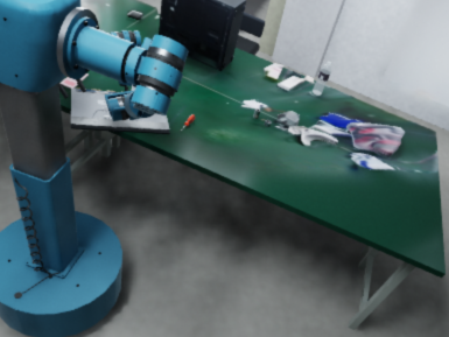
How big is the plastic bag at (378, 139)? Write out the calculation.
True size ≈ 28.1 cm
Endpoints: (352, 136), (401, 143)
Size in pixels = √((401 − 352)² + (143 − 136)²) = 49 px
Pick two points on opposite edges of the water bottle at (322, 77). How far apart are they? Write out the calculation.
True size ≈ 20.3 cm
Endpoints: (316, 95), (329, 61)
Size in pixels = √((329 − 316)² + (95 − 61)²) = 36 px
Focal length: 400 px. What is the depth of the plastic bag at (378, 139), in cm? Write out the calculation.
Depth = focal length × true size / size in pixels = 400 × 28.1 / 49 = 229.4 cm
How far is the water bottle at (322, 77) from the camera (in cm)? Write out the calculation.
Depth = focal length × true size / size in pixels = 400 × 20.3 / 36 = 225.6 cm
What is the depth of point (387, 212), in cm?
186.0
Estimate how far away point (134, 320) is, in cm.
197.7
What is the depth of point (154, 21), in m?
2.504
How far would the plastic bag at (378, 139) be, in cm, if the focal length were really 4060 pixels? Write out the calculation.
Depth = focal length × true size / size in pixels = 4060 × 28.1 / 49 = 2328.3 cm
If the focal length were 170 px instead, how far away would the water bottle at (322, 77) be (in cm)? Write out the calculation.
Depth = focal length × true size / size in pixels = 170 × 20.3 / 36 = 95.9 cm
